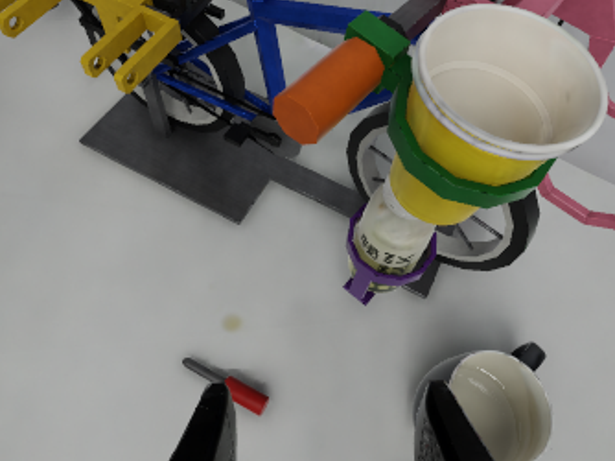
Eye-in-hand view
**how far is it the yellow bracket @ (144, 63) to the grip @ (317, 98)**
20.6 cm.

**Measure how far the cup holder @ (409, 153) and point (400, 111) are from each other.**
2.0 cm.

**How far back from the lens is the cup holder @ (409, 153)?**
20.1 cm.

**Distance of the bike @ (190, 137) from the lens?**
55.0 cm.

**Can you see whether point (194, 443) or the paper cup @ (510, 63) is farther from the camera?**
The paper cup @ (510, 63).

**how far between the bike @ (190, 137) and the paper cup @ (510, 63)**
40.4 cm.

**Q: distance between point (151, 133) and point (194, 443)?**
49.9 cm.

